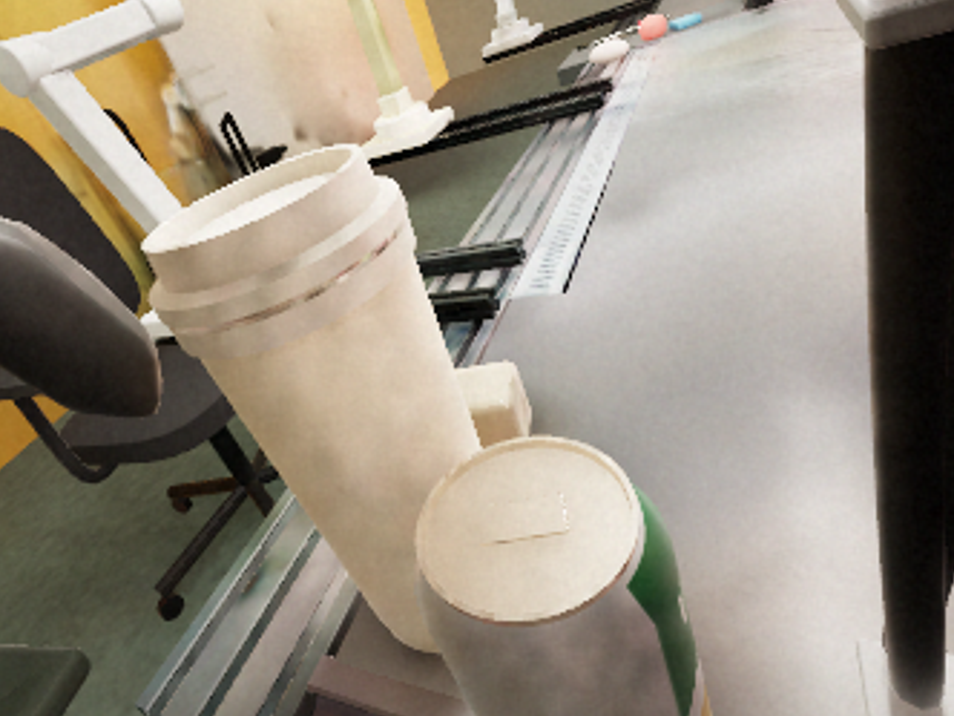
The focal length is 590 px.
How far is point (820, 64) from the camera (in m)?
0.672
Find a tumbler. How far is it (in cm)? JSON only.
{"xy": [317, 242], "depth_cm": 15.9}
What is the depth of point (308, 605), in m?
0.294
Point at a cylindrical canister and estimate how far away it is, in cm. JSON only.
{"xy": [547, 677], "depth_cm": 12.3}
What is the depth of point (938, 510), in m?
0.102
